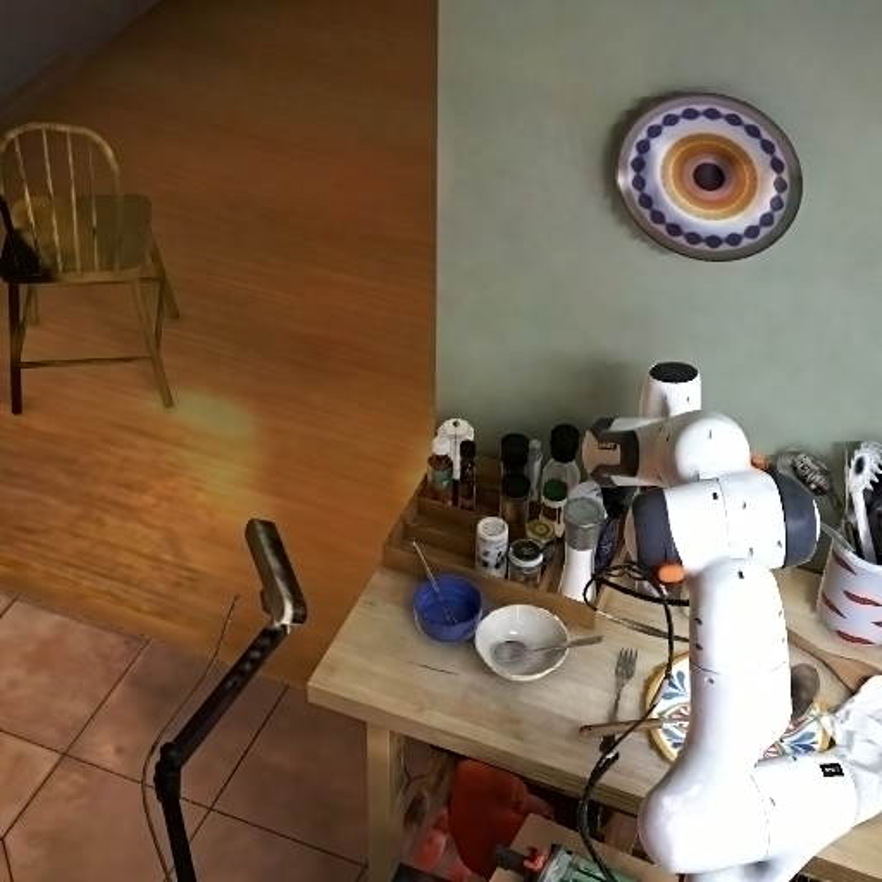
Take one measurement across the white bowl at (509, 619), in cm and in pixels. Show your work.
Actual size ≈ 14.3 cm
Edge pixels: (475, 642), (570, 642)
Size in pixels = 570 − 475 = 95 px
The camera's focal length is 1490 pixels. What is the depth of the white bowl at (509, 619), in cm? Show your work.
Depth = focal length × actual size / size in pixels = 1490 × 14.3 / 95 = 224.3 cm
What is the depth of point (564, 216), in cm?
220.5
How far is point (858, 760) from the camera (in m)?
2.116
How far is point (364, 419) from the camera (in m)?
4.133
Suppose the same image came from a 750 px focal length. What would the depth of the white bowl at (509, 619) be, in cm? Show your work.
Depth = focal length × actual size / size in pixels = 750 × 14.3 / 95 = 112.9 cm
